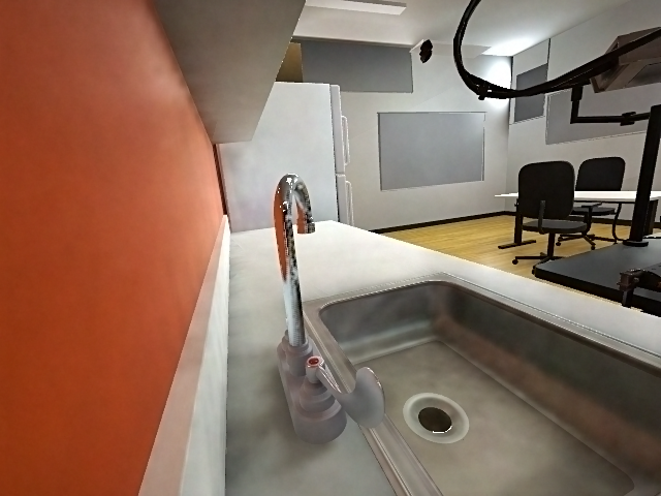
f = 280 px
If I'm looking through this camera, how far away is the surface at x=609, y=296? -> 0.544m
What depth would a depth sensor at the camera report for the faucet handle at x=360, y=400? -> 0.194m
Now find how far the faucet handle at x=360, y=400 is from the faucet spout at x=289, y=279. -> 0.134m
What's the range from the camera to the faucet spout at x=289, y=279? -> 0.287m
